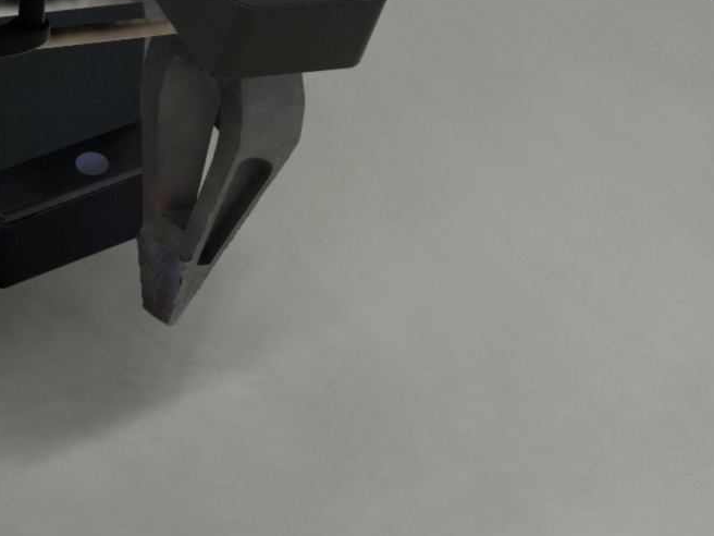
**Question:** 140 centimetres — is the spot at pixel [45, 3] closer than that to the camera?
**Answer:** yep

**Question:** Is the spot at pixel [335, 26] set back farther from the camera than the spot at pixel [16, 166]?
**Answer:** nope

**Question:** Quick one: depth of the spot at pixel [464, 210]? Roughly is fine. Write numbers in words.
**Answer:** one hundred fifty-six centimetres

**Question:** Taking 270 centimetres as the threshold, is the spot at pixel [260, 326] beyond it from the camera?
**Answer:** nope

